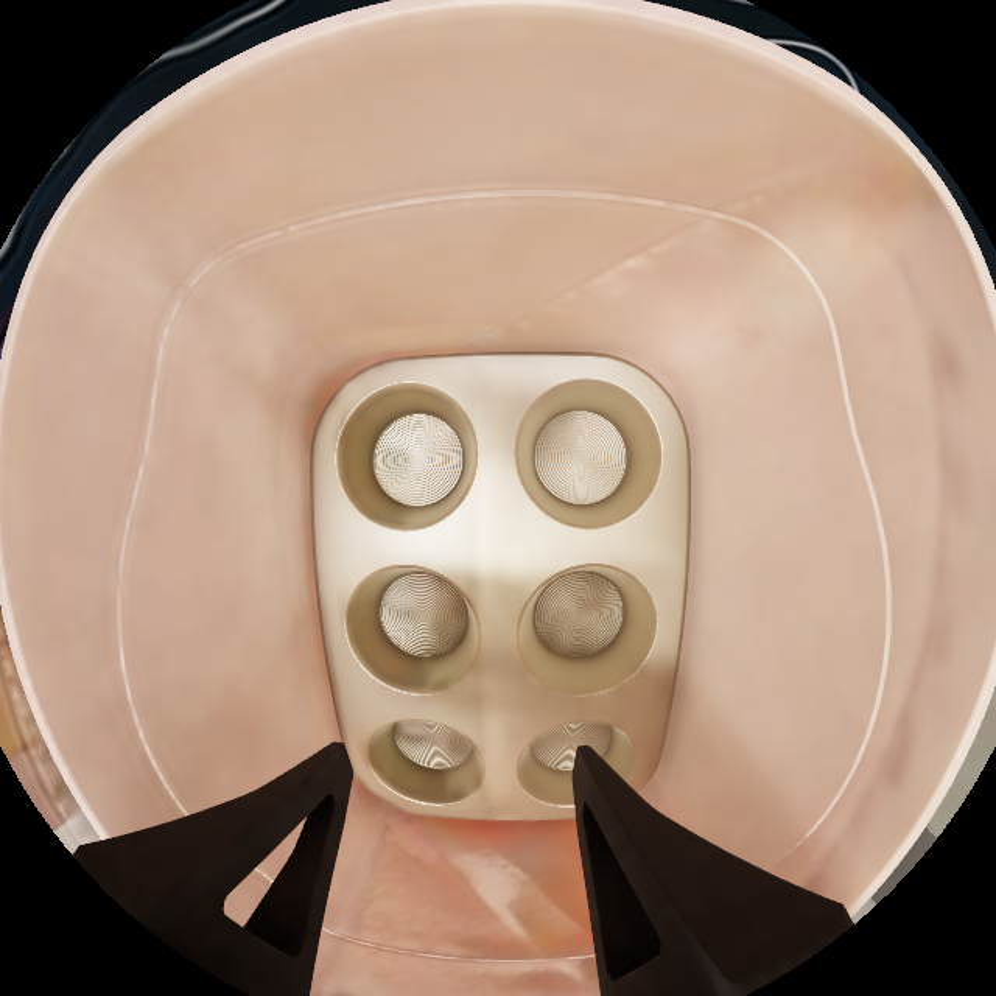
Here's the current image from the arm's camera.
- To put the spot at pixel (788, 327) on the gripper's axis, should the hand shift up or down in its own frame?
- Up.
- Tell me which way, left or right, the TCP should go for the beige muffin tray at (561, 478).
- Right.
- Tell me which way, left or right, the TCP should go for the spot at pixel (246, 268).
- Left.
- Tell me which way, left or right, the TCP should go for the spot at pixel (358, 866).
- Left.
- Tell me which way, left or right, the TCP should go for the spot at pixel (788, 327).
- Right.
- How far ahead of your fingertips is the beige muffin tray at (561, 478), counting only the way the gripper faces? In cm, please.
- 11.9 centimeters.
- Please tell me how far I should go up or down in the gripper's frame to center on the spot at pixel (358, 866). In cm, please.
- 13.9 centimeters down.
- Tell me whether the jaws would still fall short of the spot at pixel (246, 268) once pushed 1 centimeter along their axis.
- Yes.
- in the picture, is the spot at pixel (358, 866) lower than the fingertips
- Yes.
